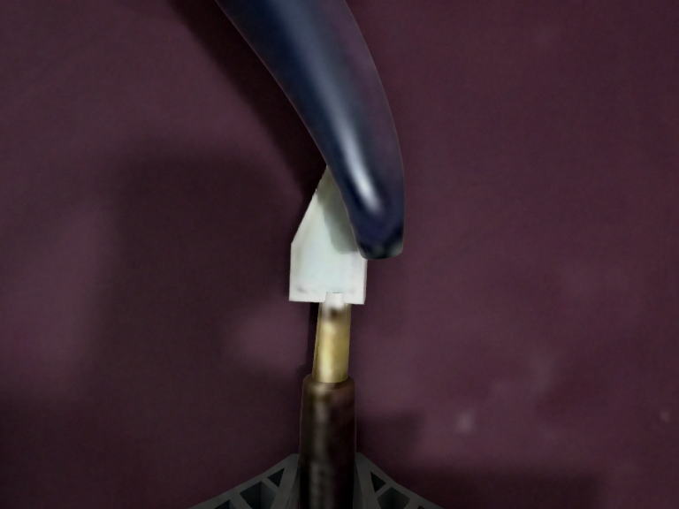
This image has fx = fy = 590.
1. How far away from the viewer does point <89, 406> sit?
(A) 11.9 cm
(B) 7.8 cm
A
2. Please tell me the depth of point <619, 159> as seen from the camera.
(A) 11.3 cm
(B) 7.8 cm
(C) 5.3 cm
A
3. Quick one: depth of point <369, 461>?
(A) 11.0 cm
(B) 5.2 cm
A
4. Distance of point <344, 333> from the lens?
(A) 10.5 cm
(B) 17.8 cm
A
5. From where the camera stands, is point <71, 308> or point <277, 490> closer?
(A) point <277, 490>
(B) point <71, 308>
A
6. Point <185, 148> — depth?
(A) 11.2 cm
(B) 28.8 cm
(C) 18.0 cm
A
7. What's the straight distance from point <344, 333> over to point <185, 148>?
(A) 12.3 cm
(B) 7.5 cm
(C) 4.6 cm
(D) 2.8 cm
C
